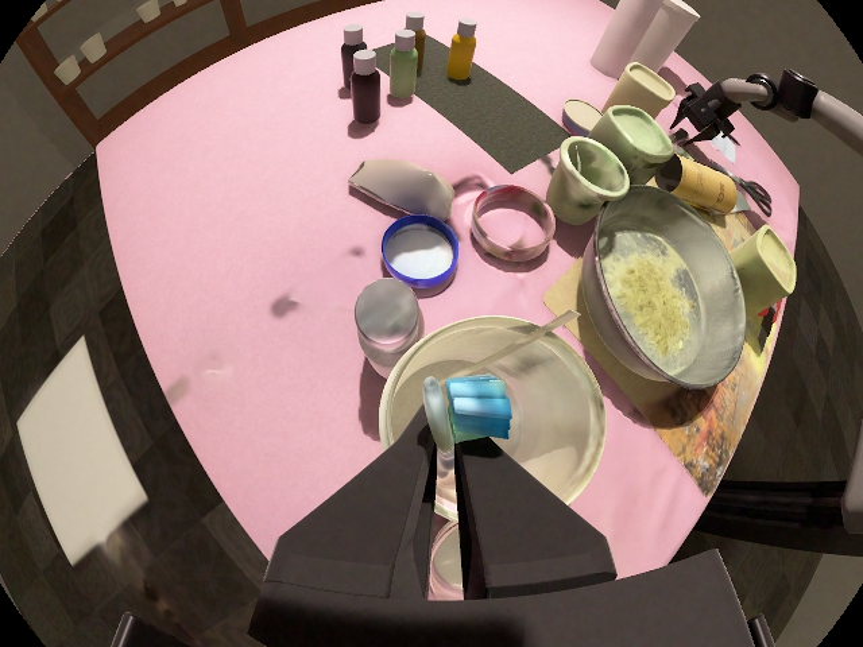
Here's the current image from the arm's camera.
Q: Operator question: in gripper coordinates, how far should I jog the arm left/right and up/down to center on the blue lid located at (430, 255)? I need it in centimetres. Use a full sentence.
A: To line the gripper up with the blue lid located at (430, 255) in its own frame, it should move 1.3 cm left and 1.7 cm down.
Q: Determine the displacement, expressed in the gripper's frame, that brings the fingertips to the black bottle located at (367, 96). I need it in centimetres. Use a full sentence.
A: In the end effector's own frame, reaching the black bottle located at (367, 96) takes a move of 8.8 cm left, 15.2 cm up and 32.6 cm forward.
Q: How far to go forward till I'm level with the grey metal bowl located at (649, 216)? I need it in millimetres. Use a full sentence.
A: Moving straight along its axis, the tool tip reaches the level of the grey metal bowl located at (649, 216) after 295 mm.
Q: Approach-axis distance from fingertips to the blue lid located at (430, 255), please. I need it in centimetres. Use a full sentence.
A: For the fingertips to be even with the blue lid located at (430, 255), the arm must advance 23.1 cm.
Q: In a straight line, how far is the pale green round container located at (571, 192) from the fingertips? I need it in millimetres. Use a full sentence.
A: The pale green round container located at (571, 192) lies roughly 289 mm from the fingertips.
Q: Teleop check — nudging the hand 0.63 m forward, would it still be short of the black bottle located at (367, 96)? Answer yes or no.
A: no
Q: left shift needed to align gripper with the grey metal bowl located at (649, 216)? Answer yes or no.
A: no
